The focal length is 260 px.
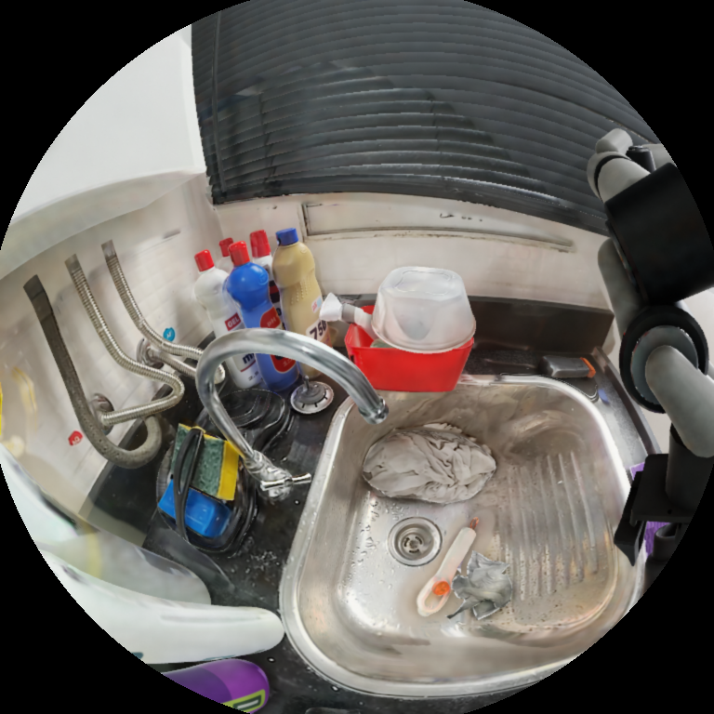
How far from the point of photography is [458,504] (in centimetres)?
41.0

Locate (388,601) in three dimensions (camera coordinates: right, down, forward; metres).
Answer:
(0.051, 0.402, 0.283)

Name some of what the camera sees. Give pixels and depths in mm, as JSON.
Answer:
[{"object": "upturned clear food tub", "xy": [405, 293], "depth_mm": 308}, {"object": "tap spout", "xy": [324, 359], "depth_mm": 147}, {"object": "blue cleaner bottle", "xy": [258, 306], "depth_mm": 344}, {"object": "grey rag", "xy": [416, 470], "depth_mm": 410}, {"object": "grey utensil", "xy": [557, 365], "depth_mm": 349}]

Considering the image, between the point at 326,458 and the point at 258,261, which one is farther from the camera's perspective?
the point at 258,261

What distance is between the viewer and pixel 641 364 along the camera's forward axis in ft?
0.227

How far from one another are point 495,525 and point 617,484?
0.220 m

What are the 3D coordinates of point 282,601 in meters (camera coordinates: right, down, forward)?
(-0.077, 0.251, 0.169)

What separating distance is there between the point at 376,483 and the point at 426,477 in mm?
102

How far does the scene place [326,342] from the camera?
0.449 meters

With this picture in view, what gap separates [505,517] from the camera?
0.331m

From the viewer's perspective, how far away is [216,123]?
0.789 ft

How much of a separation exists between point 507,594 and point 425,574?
0.149 m

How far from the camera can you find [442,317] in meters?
0.295

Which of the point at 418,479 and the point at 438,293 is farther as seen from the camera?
the point at 418,479

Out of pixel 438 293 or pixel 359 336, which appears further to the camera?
pixel 359 336

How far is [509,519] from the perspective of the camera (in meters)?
0.321

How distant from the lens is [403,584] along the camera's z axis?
1.008 feet

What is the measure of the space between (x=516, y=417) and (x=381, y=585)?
38.7 cm
